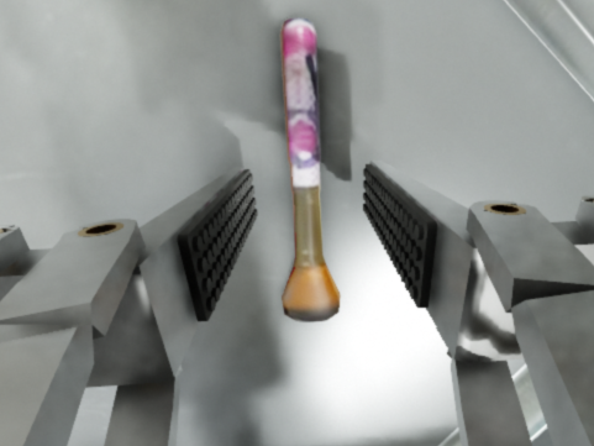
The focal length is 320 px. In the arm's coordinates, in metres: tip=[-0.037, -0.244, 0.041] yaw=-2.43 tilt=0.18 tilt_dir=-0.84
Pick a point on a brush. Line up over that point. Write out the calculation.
Brush: pixel (313, 273)
Where the gripper would land: (309, 188)
Error right in the image ≈ -0.001 m
Error up in the image ≈ -0.044 m
Image right, in the arm's axes = (cos(yaw), sin(yaw)) = (cos(-2.43), sin(-2.43)) = (-0.757, -0.653)
Image up, in the arm's axes = (-sin(yaw), cos(yaw)) = (0.653, -0.757)
Move = error right * image right + error up * image up = -0.001 * (-0.757, -0.653) + (-0.044) * (0.653, -0.757) = (-0.028, 0.034) m
Target = tip + move = (-0.037, -0.244) + (-0.028, 0.034) = (-0.065, -0.210) m
Distance to move = sqrt((-0.028)^2 + 0.034^2) = 0.044 m
Lined up before the move (within 0.02 m)? 0.044 >= 0.02, so no
